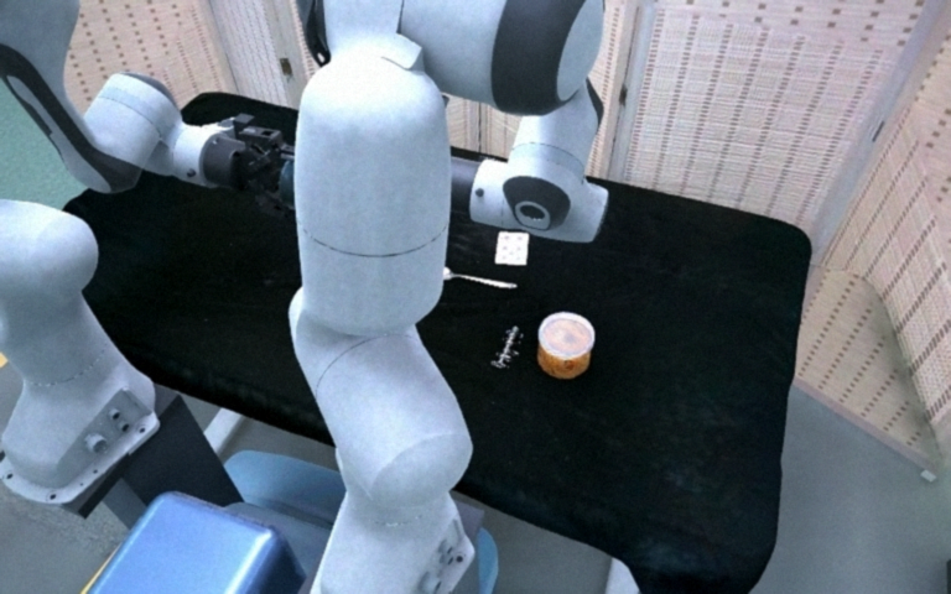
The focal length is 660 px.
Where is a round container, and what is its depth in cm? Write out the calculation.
Position in the image: (544, 358)
Endpoints: (537, 357), (588, 365)
Size in pixels = sqrt((588 - 537)^2 + (365 - 357)^2) = 52 px
Actual size ≈ 7.9 cm
Distance from the camera = focal length * actual size / size in pixels = 660 * 7.9 / 52 = 100.3 cm
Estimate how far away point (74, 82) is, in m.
1.789
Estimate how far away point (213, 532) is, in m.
0.865
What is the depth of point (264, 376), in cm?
104.8
